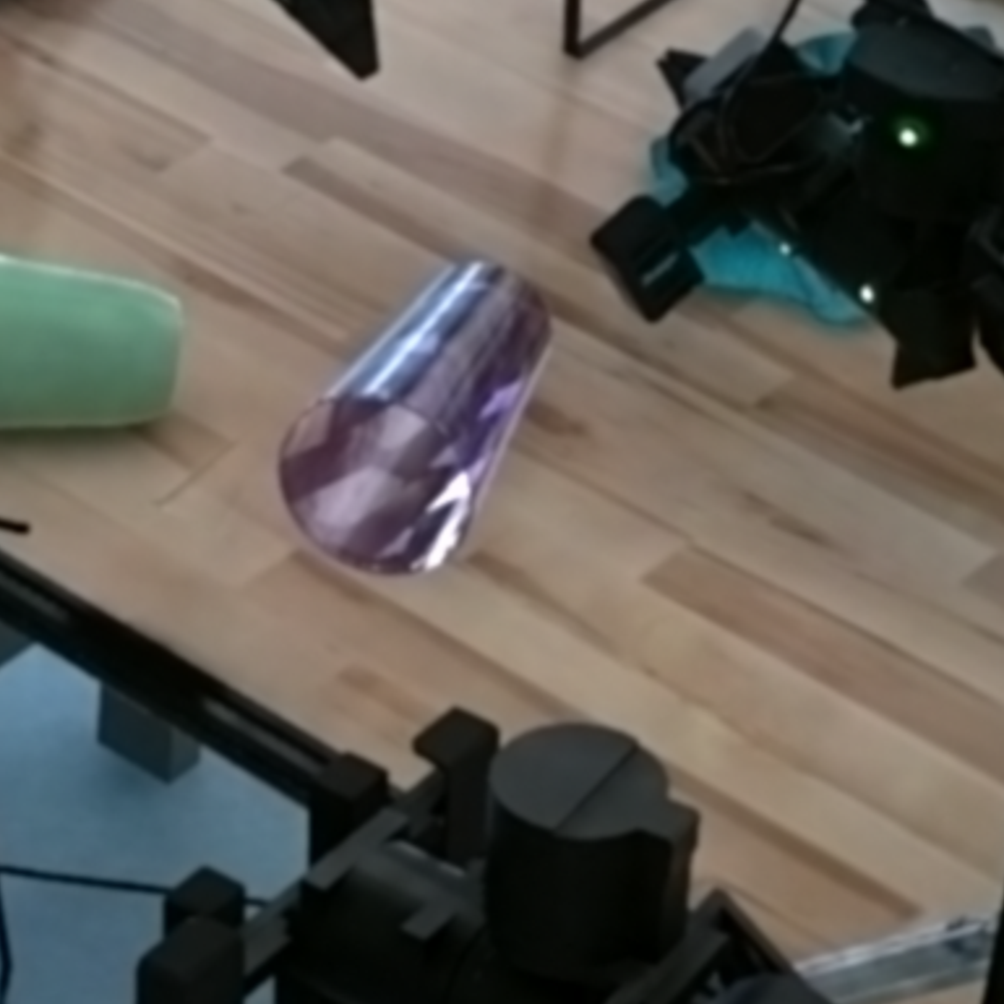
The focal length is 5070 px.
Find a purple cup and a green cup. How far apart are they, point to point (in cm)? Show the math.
Purple cup: pixel (415, 421), depth ≈ 229.1 cm
Green cup: pixel (53, 366), depth ≈ 224.6 cm
Difference in the image plane ≈ 16.6 cm
Depth difference = 229.1 - 224.6 = 4.5 cm
Straight-line distance = √(difference in the image plane² + depth difference²) = √(16.6² + 4.5²) = 17.2 cm
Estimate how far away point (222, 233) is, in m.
2.417
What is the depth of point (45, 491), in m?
2.255
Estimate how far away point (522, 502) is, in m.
2.259
